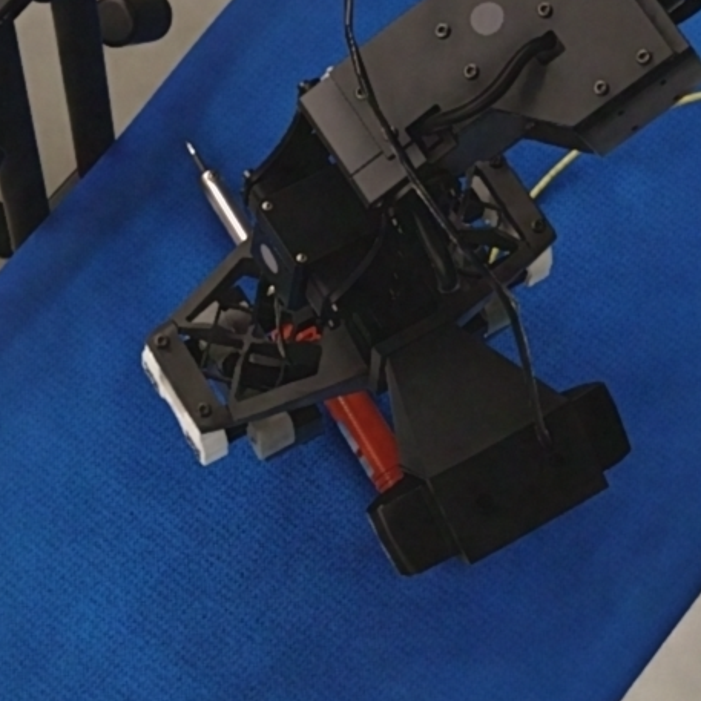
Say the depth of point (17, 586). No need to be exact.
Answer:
approx. 101cm
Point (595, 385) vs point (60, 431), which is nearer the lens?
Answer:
point (595, 385)
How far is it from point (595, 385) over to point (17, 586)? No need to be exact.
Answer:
approx. 26cm
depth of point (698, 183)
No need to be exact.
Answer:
approx. 109cm
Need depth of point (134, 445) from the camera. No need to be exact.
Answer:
approx. 104cm
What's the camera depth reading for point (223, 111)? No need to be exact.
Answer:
approx. 110cm
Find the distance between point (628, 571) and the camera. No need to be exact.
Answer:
approx. 102cm
